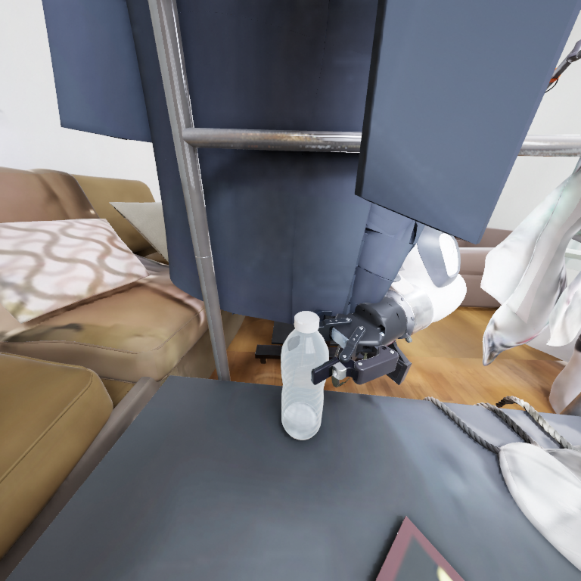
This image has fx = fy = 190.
The camera is separated from the water bottle at x=296, y=377 by 23 centimeters.
The camera is separated from the white patterned cloth at x=546, y=296 by 30 centimeters.
The camera is separated from the patterned cushion at x=66, y=264 by 59 centimeters.
The camera is separated from the metal clothes rack at x=179, y=89 by 21 centimeters.
